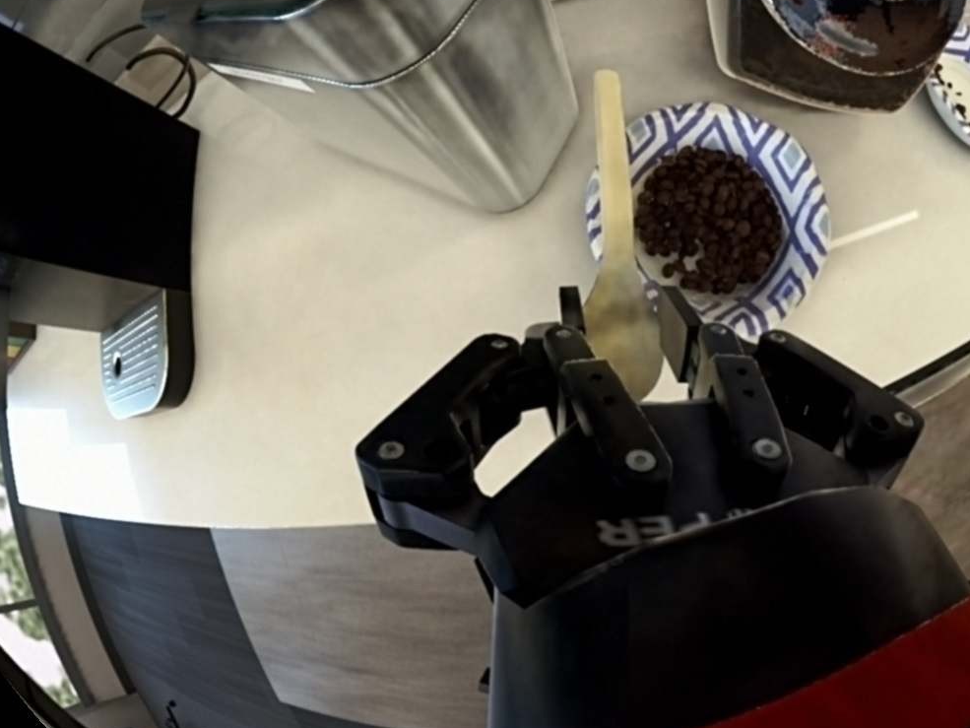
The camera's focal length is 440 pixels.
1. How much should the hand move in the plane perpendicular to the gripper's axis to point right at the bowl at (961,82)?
right 36.7 centimeters / up 17.1 centimeters
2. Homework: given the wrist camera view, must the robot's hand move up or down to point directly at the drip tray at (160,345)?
down
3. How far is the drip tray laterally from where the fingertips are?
left 41.0 centimeters
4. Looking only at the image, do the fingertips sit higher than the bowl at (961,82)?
no
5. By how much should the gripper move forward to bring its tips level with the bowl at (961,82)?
13.7 centimeters
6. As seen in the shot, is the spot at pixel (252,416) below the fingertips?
yes
